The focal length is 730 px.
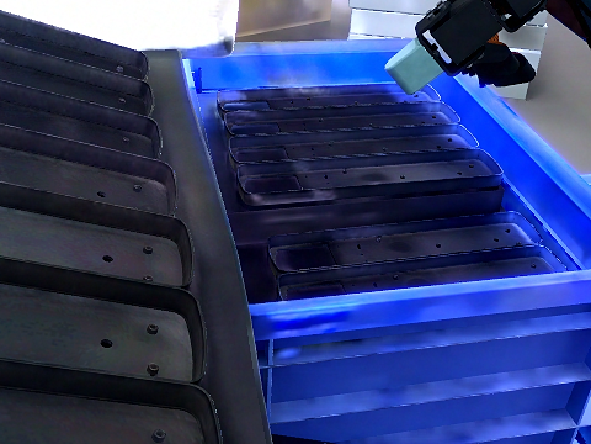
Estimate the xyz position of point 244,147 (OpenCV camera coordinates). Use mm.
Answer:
(-69, -101, 996)

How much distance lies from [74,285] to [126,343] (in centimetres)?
4.5

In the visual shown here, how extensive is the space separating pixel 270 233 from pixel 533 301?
332 millimetres

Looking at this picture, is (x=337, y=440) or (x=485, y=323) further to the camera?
(x=337, y=440)

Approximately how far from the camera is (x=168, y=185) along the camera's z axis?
1.745ft

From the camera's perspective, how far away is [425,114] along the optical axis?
1112 millimetres

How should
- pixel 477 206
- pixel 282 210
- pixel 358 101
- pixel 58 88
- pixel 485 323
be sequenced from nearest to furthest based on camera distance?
1. pixel 58 88
2. pixel 485 323
3. pixel 282 210
4. pixel 477 206
5. pixel 358 101

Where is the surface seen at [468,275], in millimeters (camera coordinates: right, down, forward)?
(205, 63, 861)

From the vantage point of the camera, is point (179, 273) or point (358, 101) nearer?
point (179, 273)

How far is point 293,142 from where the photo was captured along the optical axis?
3.312 feet

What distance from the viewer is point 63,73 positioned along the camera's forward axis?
636 mm

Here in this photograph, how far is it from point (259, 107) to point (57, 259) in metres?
0.716

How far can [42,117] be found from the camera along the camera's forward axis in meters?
0.565

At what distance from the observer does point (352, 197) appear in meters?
0.902

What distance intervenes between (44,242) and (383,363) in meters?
0.409

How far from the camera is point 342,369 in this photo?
0.733m

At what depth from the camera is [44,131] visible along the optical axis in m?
0.550
